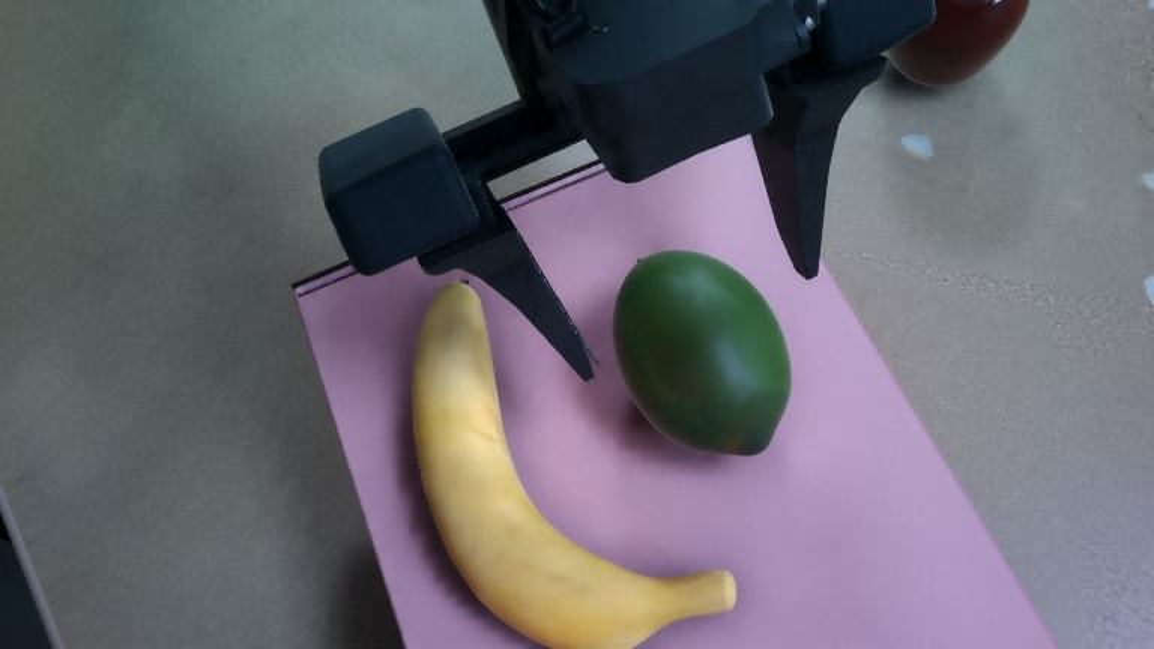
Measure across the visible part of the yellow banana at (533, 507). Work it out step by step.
Real size ≈ 12.5 cm
Endpoints: (413, 373), (649, 635)
Size in pixels = √((649 − 413)² + (635 − 373)²) = 353 px
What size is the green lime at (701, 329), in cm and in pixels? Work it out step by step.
Real size ≈ 7.0 cm
Endpoints: (701, 252), (701, 452)
Size in pixels = 452 − 252 = 200 px
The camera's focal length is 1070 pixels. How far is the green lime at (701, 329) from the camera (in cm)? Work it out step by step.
Depth = focal length × real size / size in pixels = 1070 × 7.0 / 200 = 37.5 cm
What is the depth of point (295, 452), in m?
0.544
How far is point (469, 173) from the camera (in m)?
0.302
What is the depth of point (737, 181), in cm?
44.8
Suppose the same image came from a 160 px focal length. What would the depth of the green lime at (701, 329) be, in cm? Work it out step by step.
Depth = focal length × real size / size in pixels = 160 × 7.0 / 200 = 5.6 cm
